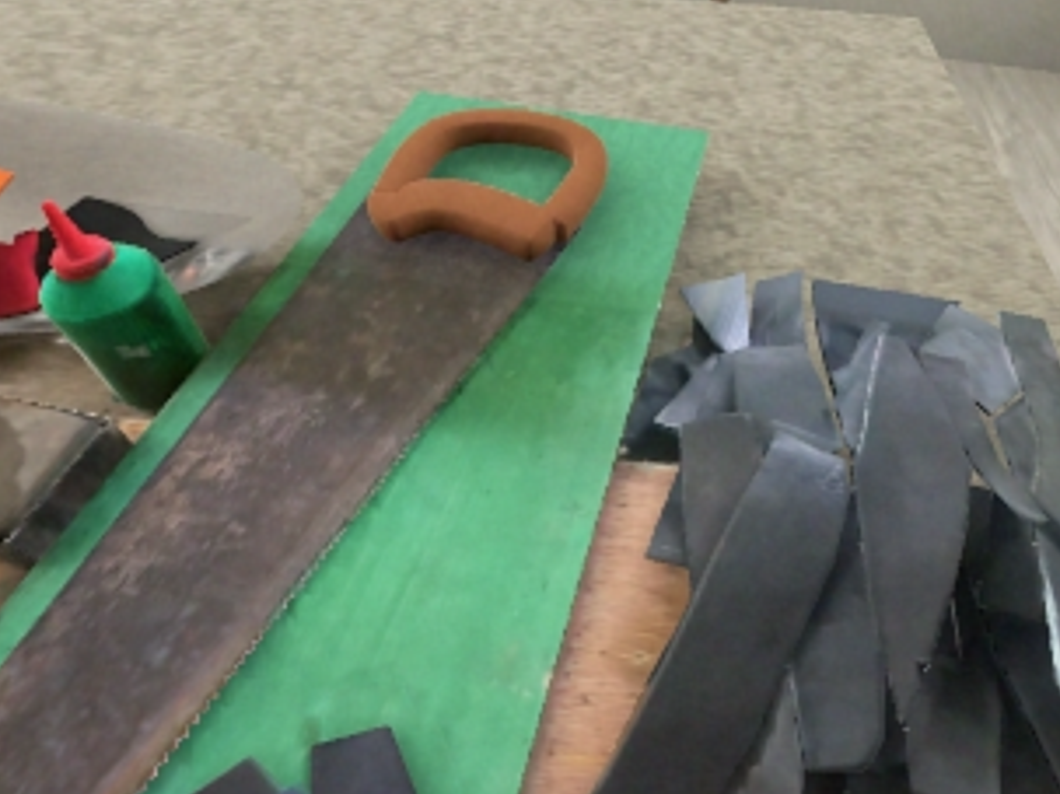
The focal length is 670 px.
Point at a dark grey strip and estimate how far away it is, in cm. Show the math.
Pixel: (729, 669)
Edge pixels: (675, 631), (779, 683)
Span in pixels = √((779 − 675)² + (683 − 631)²) = 116 px
Physical span ≈ 3.9 cm
Distance from the camera = focal length × physical span ÷ span in pixels = 670 × 3.9 ÷ 116 = 22.5 cm
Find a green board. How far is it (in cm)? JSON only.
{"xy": [495, 578], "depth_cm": 29.1}
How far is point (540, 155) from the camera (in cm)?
49.1
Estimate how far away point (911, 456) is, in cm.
27.4
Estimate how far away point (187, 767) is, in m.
0.24
